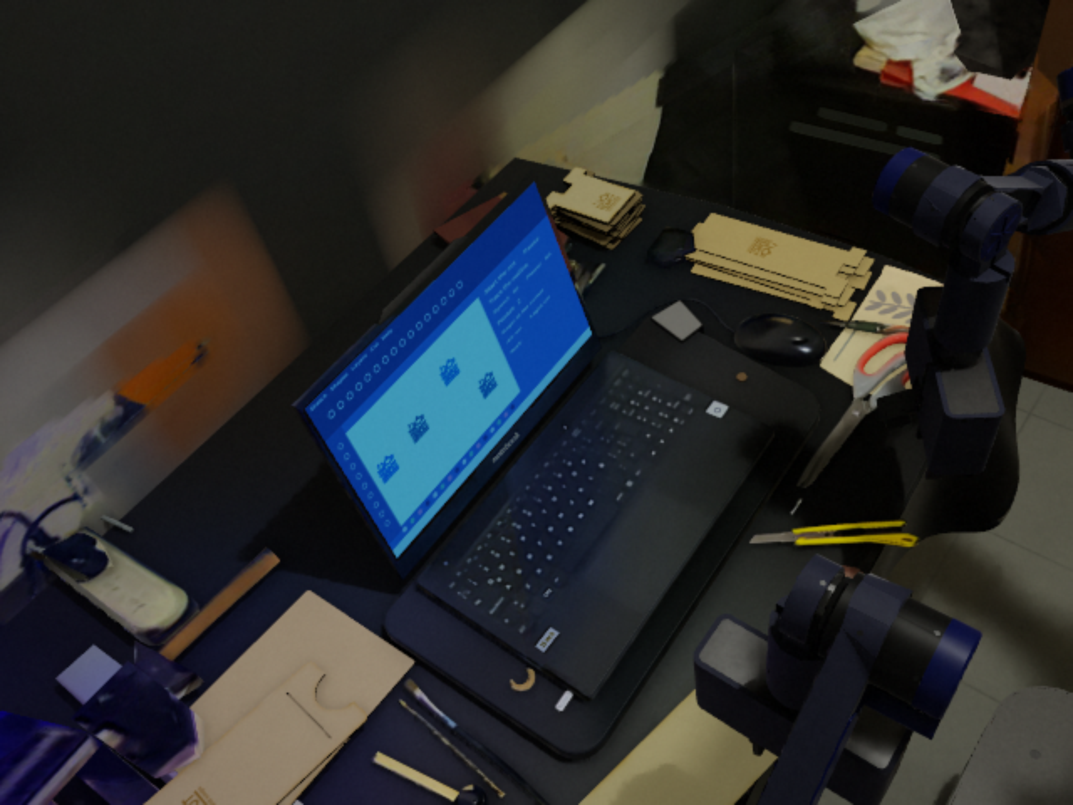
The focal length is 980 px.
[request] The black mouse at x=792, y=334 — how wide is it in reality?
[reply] 62 millimetres
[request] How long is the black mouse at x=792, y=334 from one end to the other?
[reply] 106 millimetres
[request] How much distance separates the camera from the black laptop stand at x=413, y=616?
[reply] 1027 millimetres
